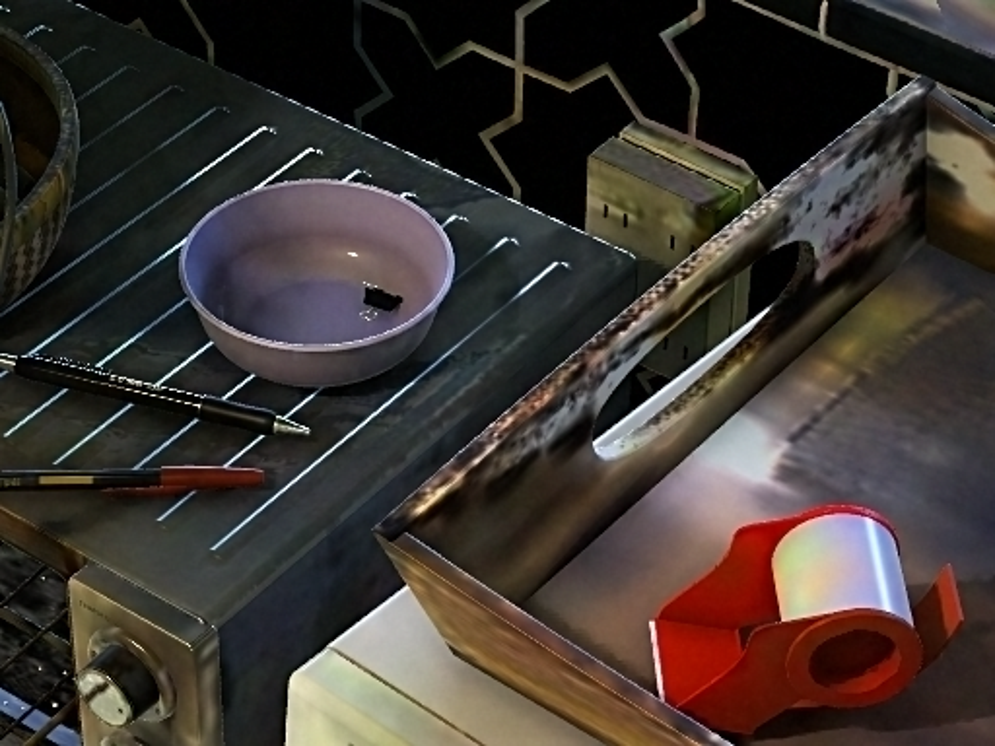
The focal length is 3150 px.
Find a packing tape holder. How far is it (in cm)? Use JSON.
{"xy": [821, 552], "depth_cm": 110.3}
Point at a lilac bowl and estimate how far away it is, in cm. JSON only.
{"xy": [269, 282], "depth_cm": 139.6}
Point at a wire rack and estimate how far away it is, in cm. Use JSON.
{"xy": [55, 721], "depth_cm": 132.9}
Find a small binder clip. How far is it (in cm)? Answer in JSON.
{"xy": [374, 296], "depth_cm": 138.4}
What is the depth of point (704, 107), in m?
1.537
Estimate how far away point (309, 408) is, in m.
1.338
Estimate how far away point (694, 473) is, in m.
1.227
